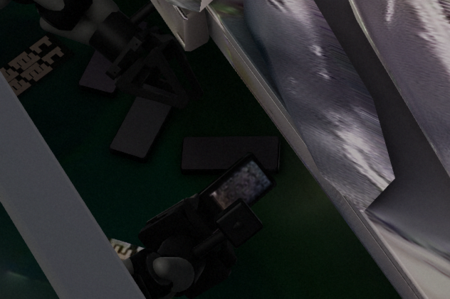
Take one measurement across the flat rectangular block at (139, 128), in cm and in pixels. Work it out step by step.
True size ≈ 5.4 cm
Edges: (123, 120), (159, 139)
Apparent size = sqrt((159 - 123)^2 + (139 - 120)^2) = 41 px
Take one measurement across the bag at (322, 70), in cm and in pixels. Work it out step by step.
True size ≈ 7.7 cm
Edges: (279, 92), (348, 58)
Apparent size = sqrt((348 - 279)^2 + (92 - 58)^2) = 77 px
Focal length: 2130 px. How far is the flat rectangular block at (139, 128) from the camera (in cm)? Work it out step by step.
Distance = focal length * true size / apparent size = 2130 * 5.4 / 41 = 280.5 cm
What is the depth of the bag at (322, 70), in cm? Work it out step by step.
Distance = focal length * true size / apparent size = 2130 * 7.7 / 77 = 213.0 cm
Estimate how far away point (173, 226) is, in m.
2.47
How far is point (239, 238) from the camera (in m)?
2.44
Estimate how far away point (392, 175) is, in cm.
202.4
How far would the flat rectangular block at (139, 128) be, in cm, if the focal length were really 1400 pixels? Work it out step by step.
Distance = focal length * true size / apparent size = 1400 * 5.4 / 41 = 184.4 cm
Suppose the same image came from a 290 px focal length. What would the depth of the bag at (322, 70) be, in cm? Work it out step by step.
Distance = focal length * true size / apparent size = 290 * 7.7 / 77 = 29.0 cm
